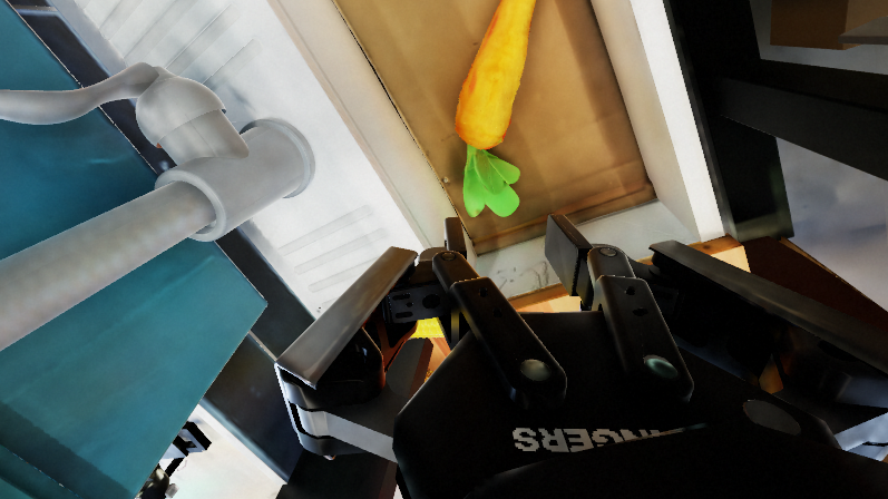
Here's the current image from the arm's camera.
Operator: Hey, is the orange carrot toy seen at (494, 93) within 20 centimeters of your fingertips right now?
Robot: yes
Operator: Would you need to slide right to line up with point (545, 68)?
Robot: yes
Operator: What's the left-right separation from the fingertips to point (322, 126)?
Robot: My estimate is 9.9 centimeters to the left.
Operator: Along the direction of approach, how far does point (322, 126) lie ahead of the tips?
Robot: I'd say 4.9 centimeters.
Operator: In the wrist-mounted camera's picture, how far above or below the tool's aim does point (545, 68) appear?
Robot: 7.4 centimeters up in the wrist view.
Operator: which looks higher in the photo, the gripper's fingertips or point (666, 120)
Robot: Point (666, 120) is higher in the photo.
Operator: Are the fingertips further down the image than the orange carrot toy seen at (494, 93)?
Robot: Yes.
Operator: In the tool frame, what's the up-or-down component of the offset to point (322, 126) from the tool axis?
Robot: Should be 4.3 centimeters up.
